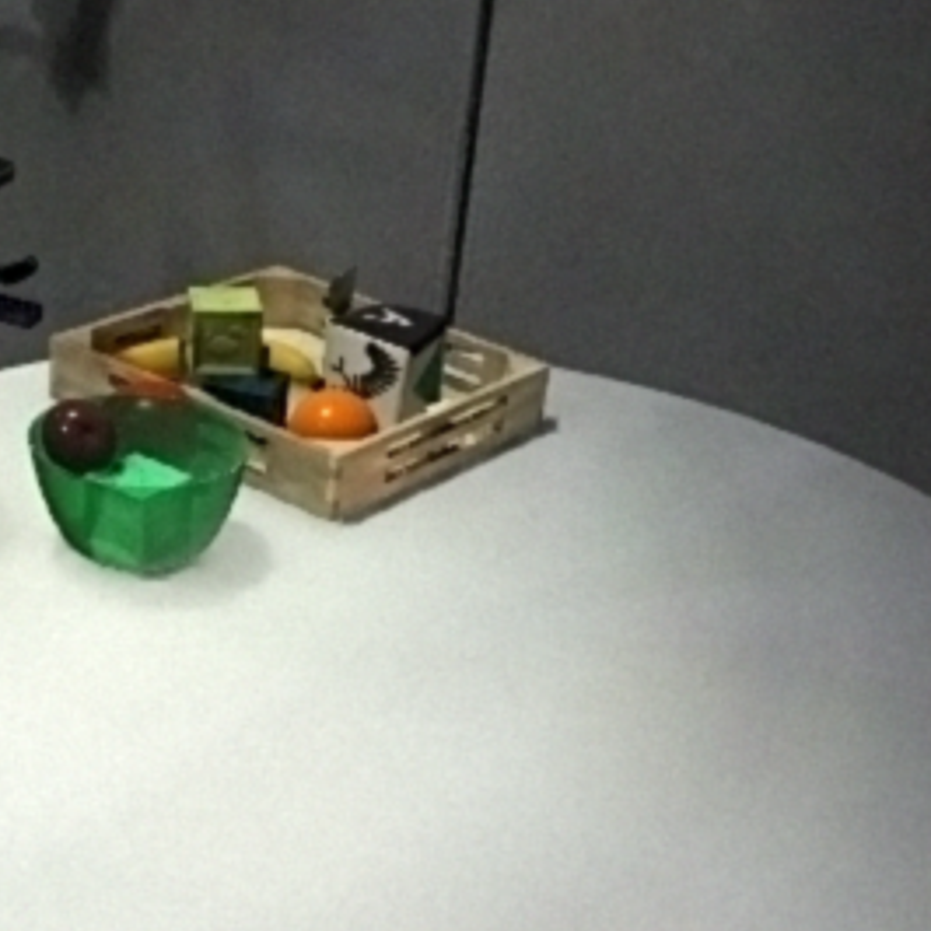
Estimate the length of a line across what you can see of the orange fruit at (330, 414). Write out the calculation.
True span ≈ 6.2 cm
Endpoints: (291, 414), (374, 414)
Span in pixels = 374 − 291 = 83 px
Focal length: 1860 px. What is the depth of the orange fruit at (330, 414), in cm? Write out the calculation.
Distance = focal length × true span / span in pixels = 1860 × 6.2 / 83 = 138.9 cm
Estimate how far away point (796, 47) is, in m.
1.931
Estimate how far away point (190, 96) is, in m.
2.326
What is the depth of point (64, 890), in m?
0.982
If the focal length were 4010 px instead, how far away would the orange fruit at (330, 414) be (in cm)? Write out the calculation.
Distance = focal length × true span / span in pixels = 4010 × 6.2 / 83 = 299.5 cm
